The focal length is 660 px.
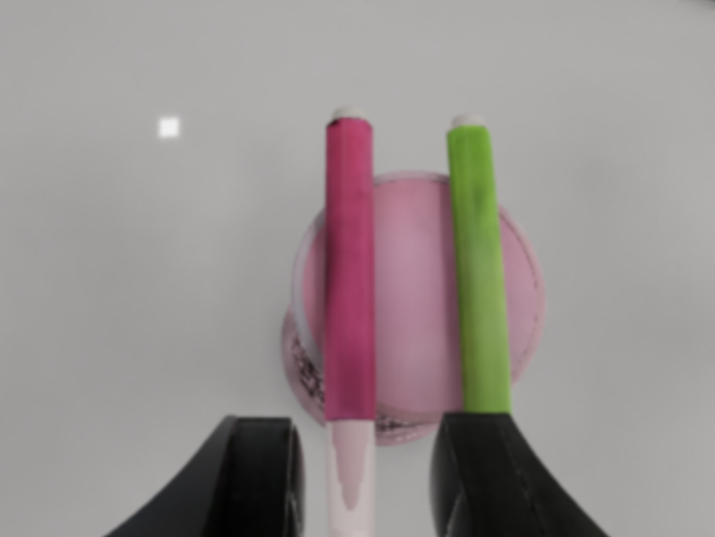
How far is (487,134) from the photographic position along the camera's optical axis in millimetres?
203

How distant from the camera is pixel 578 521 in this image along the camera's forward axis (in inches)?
3.38

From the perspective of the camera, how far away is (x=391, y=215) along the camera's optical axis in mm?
206

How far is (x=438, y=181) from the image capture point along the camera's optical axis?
0.691 ft

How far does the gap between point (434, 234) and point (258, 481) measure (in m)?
0.124

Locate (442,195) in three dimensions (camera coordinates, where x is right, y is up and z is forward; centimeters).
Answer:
(2.7, 2.3, 21.0)

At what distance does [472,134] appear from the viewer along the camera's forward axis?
0.660ft

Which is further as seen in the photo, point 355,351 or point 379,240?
point 379,240

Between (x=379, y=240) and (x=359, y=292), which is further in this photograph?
(x=379, y=240)

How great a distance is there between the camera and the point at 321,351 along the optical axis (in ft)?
0.628

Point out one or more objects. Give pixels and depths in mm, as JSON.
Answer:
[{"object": "green marker", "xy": [489, 359], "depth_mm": 181}, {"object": "pink marker", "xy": [339, 304], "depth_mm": 182}]

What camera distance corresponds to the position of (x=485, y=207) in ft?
0.637

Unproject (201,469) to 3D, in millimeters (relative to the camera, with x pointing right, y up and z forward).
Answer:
(-23, -29, 91)

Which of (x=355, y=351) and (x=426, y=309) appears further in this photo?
(x=426, y=309)

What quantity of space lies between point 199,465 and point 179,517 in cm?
1.6

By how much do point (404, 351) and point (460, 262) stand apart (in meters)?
0.031

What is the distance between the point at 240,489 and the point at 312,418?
18.3 cm

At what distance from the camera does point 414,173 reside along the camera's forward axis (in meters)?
0.210
